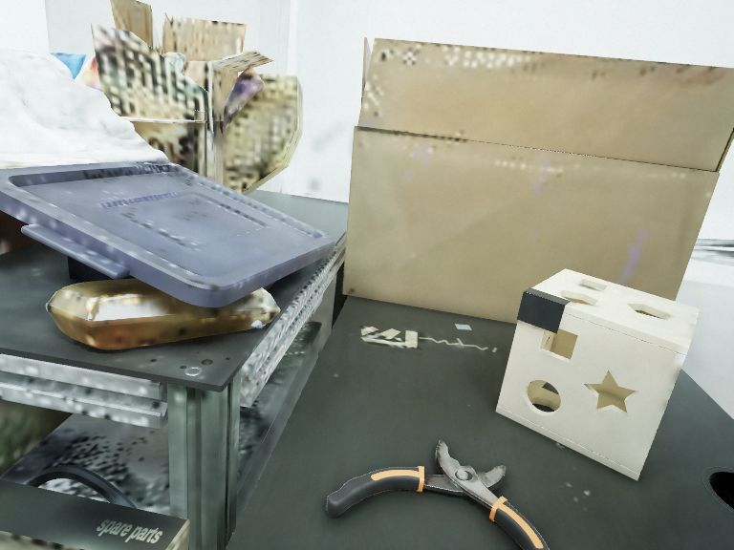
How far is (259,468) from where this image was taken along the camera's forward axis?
648mm

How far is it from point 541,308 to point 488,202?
27.2 cm

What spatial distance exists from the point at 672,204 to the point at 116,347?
70.5cm

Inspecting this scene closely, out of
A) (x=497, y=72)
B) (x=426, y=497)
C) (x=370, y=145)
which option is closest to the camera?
(x=426, y=497)

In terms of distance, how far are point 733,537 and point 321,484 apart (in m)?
0.340

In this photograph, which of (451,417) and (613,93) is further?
(613,93)

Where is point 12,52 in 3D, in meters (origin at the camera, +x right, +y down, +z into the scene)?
(-0.455, -0.287, 0.595)

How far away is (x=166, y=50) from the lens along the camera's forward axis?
937mm

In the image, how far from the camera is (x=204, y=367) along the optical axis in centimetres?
37.9

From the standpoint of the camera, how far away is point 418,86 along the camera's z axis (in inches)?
25.44

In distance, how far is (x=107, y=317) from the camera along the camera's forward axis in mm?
366

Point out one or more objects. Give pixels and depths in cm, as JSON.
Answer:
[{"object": "large cardboard box", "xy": [440, 137], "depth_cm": 66.4}, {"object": "orange handled pliers", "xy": [464, 485], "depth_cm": 38.1}, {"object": "wooden shape sorter cube", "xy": [644, 349], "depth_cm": 40.4}, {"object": "plastic lid", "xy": [218, 253], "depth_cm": 45.6}]

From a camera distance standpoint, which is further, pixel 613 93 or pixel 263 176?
pixel 263 176

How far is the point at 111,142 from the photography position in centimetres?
62.5

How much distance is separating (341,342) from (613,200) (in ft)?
1.418

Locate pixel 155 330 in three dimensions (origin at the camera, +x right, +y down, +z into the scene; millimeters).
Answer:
(-179, 47, 391)

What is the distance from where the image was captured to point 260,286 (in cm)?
44.1

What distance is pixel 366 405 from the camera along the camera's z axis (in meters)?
0.489
